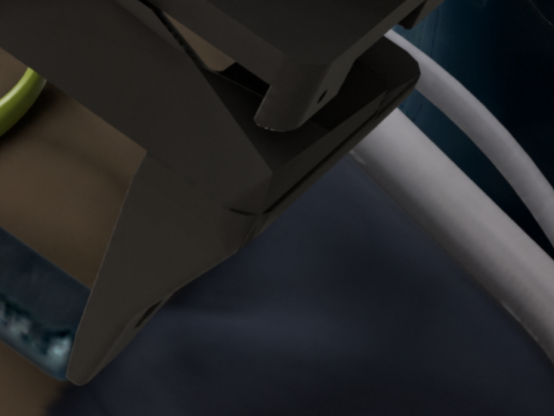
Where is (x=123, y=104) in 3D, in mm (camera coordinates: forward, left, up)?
(325, 23, 15)

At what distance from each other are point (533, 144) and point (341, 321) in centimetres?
26.7

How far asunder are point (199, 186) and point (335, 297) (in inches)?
6.01

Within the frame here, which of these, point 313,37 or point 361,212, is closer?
point 313,37

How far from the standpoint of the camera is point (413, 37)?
0.725 metres

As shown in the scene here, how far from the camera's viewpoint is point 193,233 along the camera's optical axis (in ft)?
1.082

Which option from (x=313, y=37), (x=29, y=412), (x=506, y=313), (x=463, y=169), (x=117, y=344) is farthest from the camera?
(x=463, y=169)

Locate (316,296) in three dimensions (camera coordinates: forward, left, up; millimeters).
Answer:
(470, -9, -19)

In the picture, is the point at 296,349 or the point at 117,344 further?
the point at 296,349

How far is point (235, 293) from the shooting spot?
0.461 m

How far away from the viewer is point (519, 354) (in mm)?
496

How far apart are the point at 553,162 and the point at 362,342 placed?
0.267m

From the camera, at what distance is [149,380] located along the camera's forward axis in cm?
44.2

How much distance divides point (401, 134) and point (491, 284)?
0.041 m

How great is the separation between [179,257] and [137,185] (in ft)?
0.048

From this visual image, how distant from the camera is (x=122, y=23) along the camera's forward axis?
322mm

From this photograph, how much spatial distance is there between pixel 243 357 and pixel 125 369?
2.5 cm

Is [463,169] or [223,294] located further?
[463,169]

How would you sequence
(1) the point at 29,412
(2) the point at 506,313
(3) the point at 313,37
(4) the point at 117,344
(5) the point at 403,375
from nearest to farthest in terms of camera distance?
(3) the point at 313,37 → (4) the point at 117,344 → (1) the point at 29,412 → (5) the point at 403,375 → (2) the point at 506,313

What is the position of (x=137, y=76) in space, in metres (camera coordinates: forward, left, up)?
(0.324, 0.021, 0.020)

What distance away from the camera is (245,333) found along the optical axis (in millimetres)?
453

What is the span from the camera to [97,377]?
44.4 cm

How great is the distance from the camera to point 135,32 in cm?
32.2
